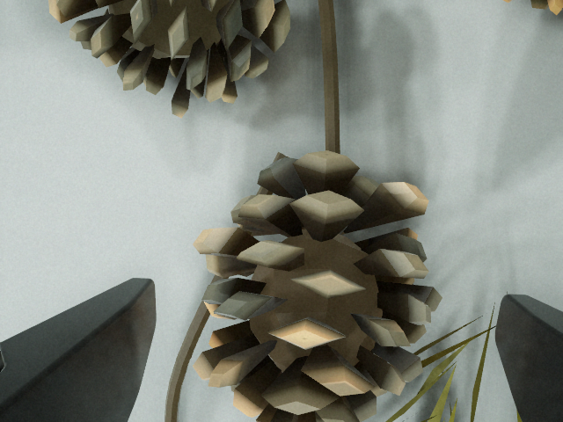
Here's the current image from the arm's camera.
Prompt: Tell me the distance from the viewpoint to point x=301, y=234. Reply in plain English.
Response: Roughly 10.7 cm.

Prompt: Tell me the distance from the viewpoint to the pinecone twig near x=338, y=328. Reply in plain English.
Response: Roughly 9.5 cm.

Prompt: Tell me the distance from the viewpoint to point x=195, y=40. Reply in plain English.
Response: Roughly 10.9 cm.

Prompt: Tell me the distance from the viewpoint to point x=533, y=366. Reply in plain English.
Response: Roughly 9.3 cm.

